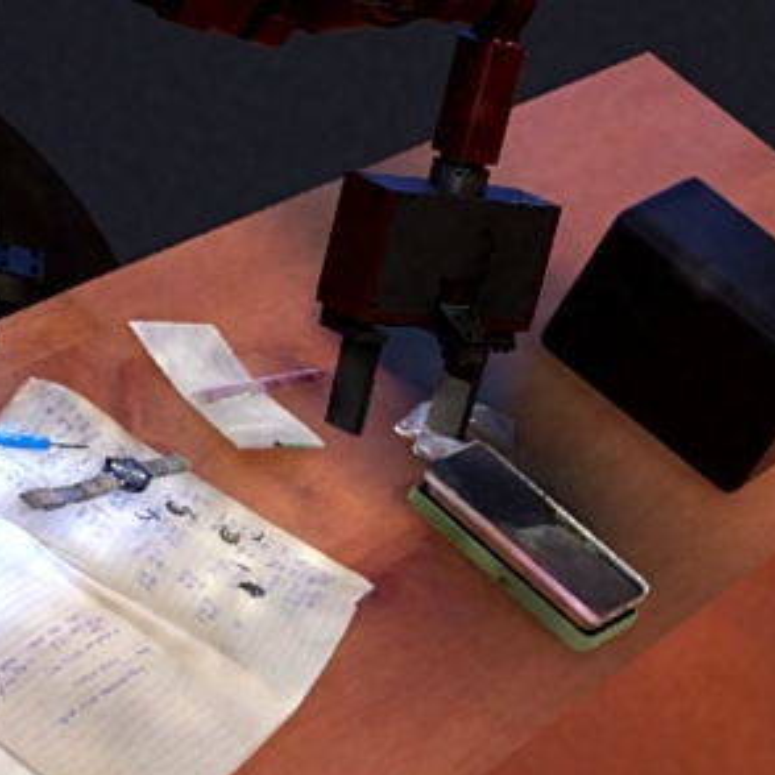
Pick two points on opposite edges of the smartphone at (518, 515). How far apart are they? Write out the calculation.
Real size ≈ 16.1 cm
Edges: (447, 453), (624, 608)
Size in the image = sqrt((624 - 447)^2 + (608 - 453)^2) = 235 px
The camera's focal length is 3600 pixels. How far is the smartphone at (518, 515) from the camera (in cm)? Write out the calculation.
Depth = focal length * real size / size in the image = 3600 * 16.1 / 235 = 246.6 cm
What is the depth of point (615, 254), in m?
2.609
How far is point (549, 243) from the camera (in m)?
2.276
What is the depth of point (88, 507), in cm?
218.6
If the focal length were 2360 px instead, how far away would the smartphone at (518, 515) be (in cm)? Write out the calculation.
Depth = focal length * real size / size in the image = 2360 * 16.1 / 235 = 161.7 cm
